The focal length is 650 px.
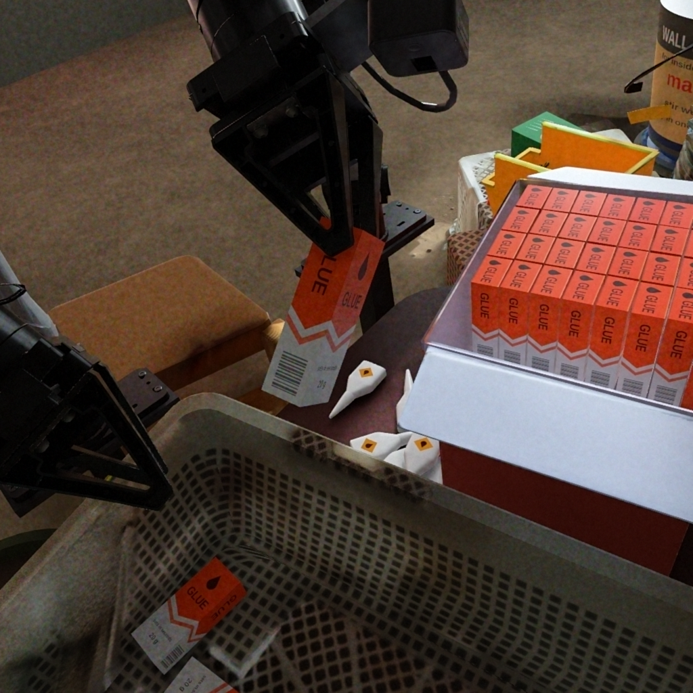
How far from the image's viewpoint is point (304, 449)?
0.490m

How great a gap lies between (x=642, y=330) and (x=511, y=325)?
102 mm

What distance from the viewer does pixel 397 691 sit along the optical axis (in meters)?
0.508

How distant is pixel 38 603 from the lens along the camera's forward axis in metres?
0.459

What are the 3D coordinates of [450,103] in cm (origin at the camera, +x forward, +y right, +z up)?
(40.8, 6.6, 15.3)

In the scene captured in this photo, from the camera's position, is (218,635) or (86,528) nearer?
(86,528)

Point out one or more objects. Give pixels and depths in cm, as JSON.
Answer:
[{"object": "orange glue box", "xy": [168, 628], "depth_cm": 55.0}, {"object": "packed orange box", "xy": [480, 304], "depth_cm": 53.9}]

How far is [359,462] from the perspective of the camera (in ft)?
1.554

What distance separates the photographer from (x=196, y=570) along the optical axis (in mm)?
610

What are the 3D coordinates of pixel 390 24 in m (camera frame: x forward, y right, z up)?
(0.296, 0.020, 0.147)

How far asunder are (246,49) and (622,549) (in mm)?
468

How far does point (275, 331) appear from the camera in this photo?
1012 mm

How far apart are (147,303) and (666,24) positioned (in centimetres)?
95.3

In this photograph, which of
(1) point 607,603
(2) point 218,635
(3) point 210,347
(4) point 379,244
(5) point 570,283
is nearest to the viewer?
(4) point 379,244

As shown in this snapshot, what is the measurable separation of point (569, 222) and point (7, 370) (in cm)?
45.4

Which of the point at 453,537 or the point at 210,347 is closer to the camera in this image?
the point at 453,537

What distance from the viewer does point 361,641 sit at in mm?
540

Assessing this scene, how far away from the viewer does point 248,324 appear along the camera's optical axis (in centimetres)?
101.4
